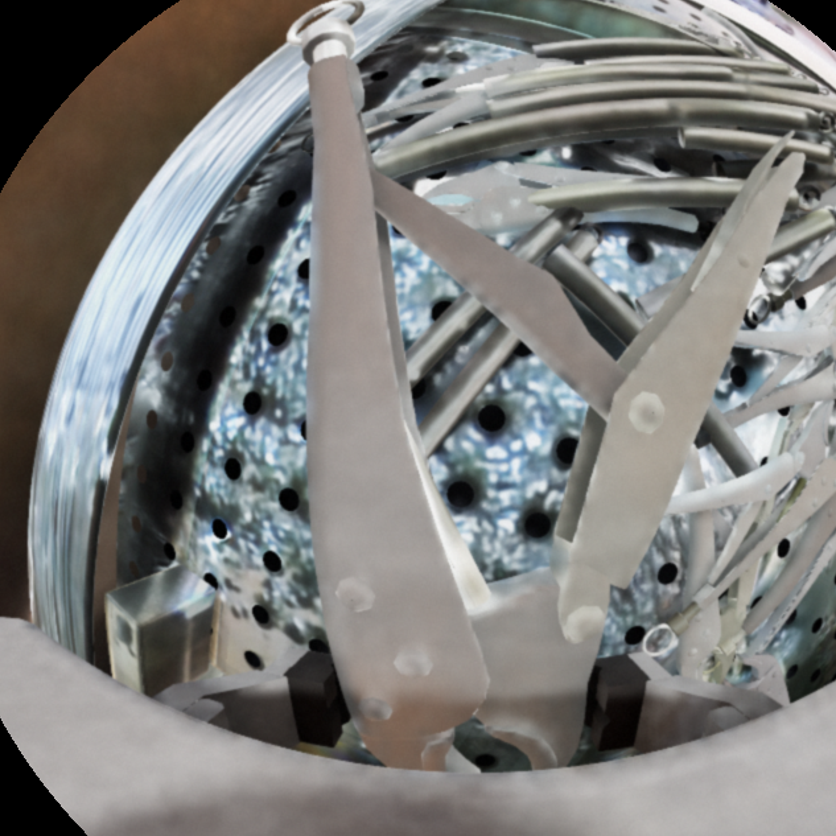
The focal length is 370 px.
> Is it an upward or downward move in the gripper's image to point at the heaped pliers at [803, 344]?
Up.
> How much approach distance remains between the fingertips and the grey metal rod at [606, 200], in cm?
9.0 centimeters.
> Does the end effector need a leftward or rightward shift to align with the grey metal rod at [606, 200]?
Right.
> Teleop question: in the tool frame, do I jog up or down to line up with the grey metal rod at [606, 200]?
Up.
